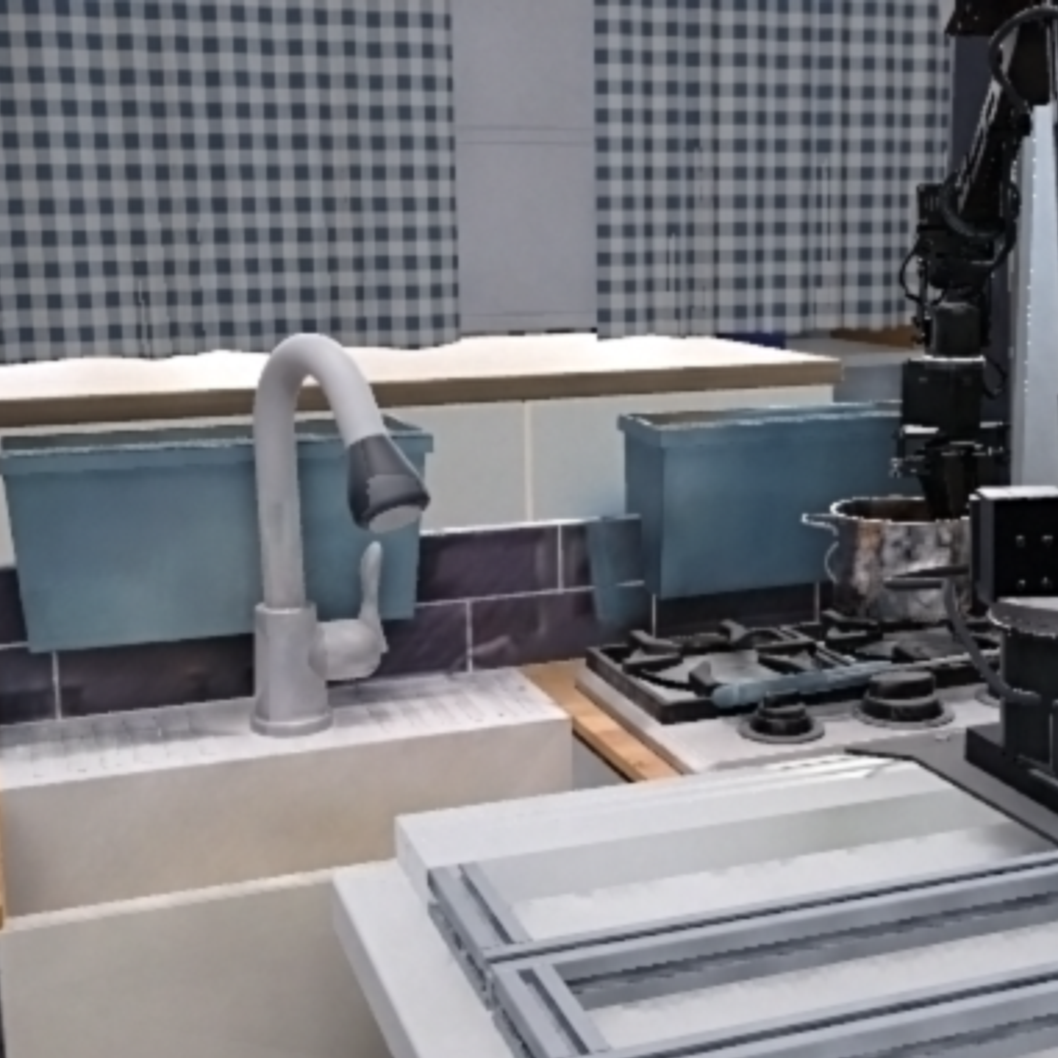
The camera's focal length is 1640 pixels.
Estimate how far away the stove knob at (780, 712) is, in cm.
89.7
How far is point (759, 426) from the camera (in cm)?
106.9
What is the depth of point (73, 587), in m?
0.943
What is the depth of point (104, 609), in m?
0.953
